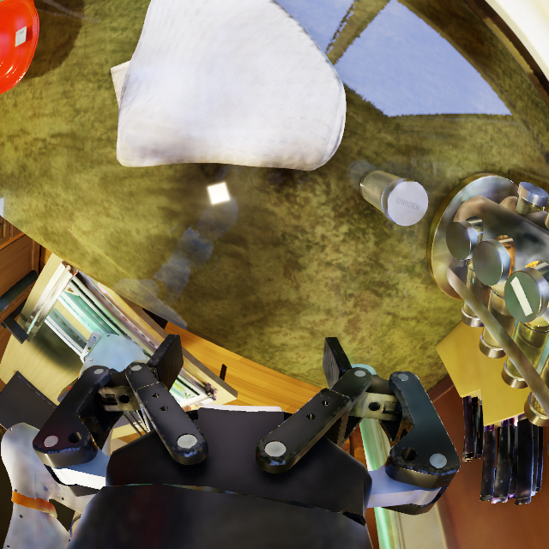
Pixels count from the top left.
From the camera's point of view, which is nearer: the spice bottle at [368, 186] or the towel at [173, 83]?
The towel is closest.
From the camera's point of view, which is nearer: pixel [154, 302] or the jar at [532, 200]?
The jar at [532, 200] is closest.
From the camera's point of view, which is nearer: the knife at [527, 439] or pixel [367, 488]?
Pixel [367, 488] is closest.
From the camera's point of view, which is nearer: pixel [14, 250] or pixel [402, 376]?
Pixel [402, 376] is closest.
